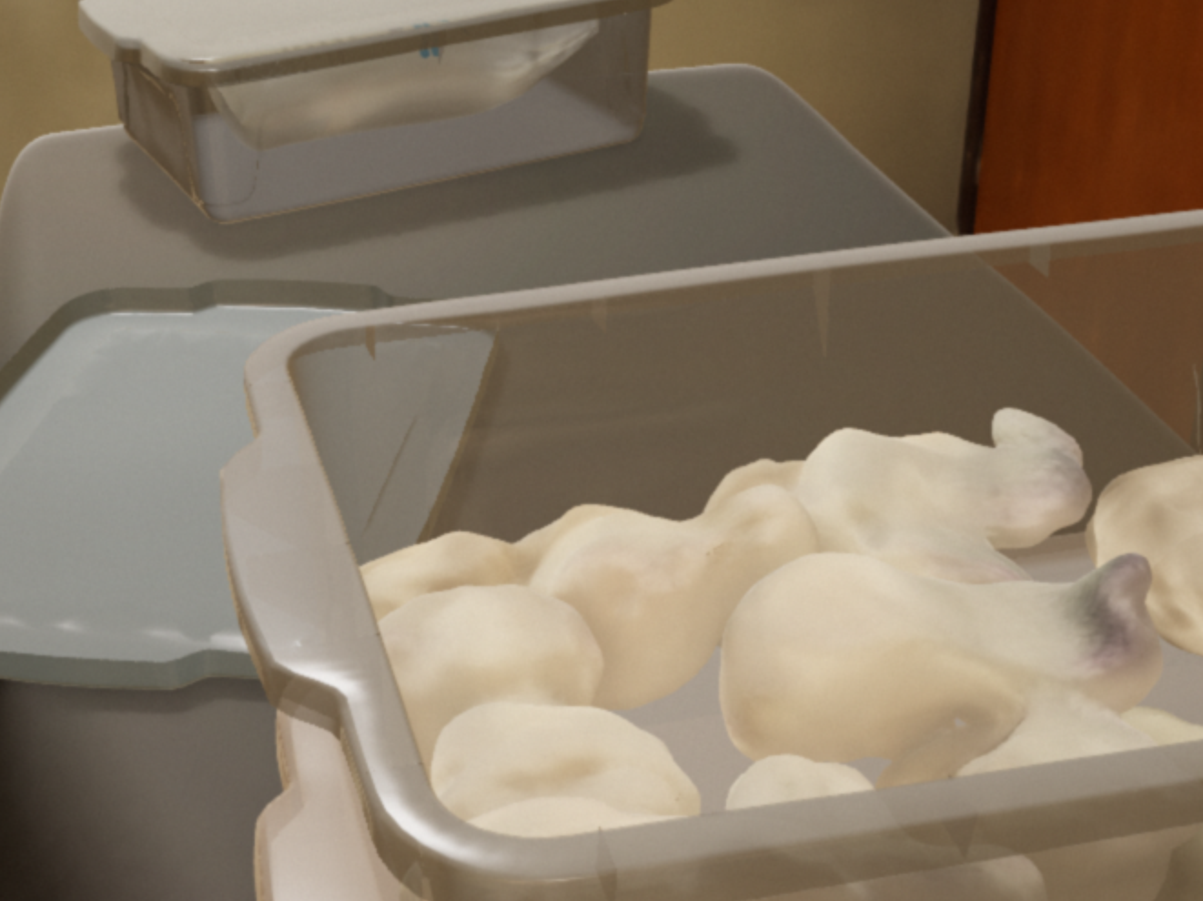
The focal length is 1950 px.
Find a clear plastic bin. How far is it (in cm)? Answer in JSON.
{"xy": [308, 133], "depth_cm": 133.8}
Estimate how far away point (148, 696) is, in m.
0.866
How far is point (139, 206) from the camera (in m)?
1.404
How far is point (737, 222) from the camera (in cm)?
130.6
